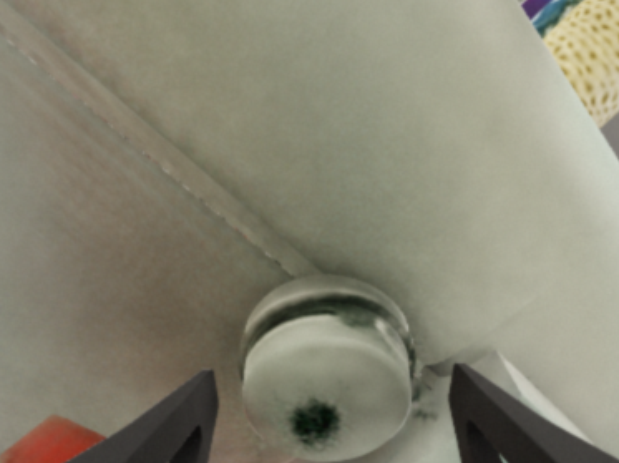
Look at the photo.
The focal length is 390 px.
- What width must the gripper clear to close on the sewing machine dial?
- approximately 53 mm
